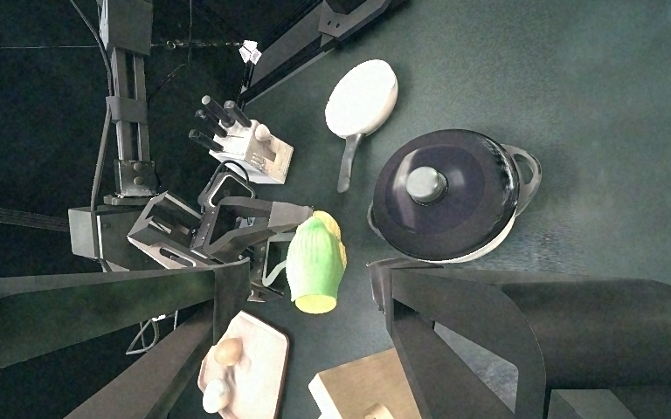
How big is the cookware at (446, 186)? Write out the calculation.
Real span ≈ 11.2 cm
Edges: (446, 129), (446, 259)
Apparent span = 259 - 129 = 130 px
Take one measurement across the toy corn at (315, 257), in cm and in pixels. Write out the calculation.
Real span ≈ 3.4 cm
Edges: (286, 260), (341, 256)
Apparent span = √((341 - 286)² + (260 - 256)²) = 55 px
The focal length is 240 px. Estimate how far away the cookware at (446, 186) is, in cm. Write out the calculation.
Distance from the camera = focal length × real span / apparent span = 240 × 11.2 / 130 = 20.7 cm
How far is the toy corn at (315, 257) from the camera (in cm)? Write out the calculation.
Distance from the camera = focal length × real span / apparent span = 240 × 3.4 / 55 = 14.8 cm
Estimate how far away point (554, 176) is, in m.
0.211
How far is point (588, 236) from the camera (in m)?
0.188
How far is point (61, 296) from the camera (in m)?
0.035
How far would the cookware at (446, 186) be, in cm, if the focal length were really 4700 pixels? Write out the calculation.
Distance from the camera = focal length × real span / apparent span = 4700 × 11.2 / 130 = 404.9 cm
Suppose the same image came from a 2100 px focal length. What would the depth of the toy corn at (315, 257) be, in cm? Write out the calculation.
Distance from the camera = focal length × real span / apparent span = 2100 × 3.4 / 55 = 129.8 cm
